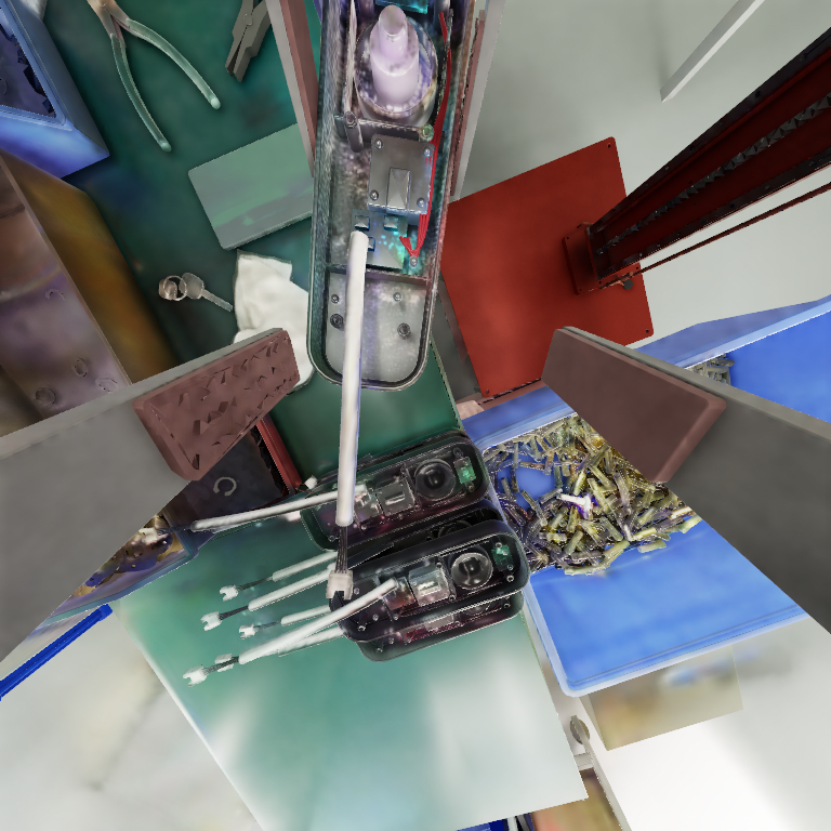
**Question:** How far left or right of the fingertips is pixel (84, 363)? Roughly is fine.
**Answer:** Left by 34 centimeters

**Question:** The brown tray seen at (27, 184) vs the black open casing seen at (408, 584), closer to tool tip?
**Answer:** The black open casing

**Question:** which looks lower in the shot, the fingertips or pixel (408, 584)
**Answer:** Pixel (408, 584)

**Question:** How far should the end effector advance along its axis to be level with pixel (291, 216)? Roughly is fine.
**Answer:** 24 centimeters

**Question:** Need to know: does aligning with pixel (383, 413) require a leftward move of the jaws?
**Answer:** Yes

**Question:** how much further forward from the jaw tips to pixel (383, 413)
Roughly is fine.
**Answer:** 16 centimeters

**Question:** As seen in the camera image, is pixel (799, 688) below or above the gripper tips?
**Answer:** Below

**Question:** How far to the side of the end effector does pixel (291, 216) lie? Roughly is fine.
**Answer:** Left by 14 centimeters

